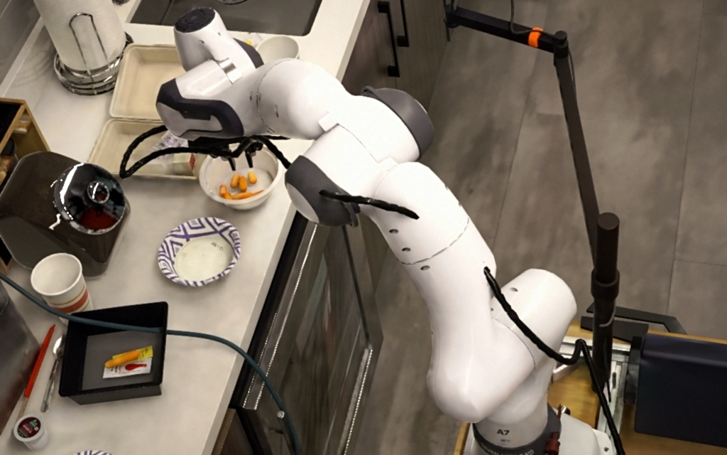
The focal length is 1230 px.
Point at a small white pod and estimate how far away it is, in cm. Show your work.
Location: (33, 437)
Endpoints: (18, 419), (47, 442)
Span in the image = sqrt((47 - 18)^2 + (442 - 419)^2) = 37 px
Actual span: about 6.1 cm
Distance from the camera = focal length * actual span / span in the image = 1230 * 6.1 / 37 = 202.8 cm
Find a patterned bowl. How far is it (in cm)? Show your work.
Location: (209, 259)
Endpoints: (159, 252), (239, 252)
Span in the image = 239 - 159 = 80 px
Actual span: about 14.6 cm
Distance from the camera = focal length * actual span / span in the image = 1230 * 14.6 / 80 = 224.5 cm
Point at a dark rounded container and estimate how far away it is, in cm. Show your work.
Location: (104, 195)
Endpoints: (63, 171), (116, 224)
Span in the image = sqrt((116 - 63)^2 + (224 - 171)^2) = 75 px
Actual span: about 12.7 cm
Distance from the camera = focal length * actual span / span in the image = 1230 * 12.7 / 75 = 208.3 cm
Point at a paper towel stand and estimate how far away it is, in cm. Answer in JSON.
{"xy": [62, 80], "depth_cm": 251.6}
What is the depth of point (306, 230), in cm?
228.6
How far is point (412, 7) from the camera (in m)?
3.055
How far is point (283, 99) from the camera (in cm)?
165.1
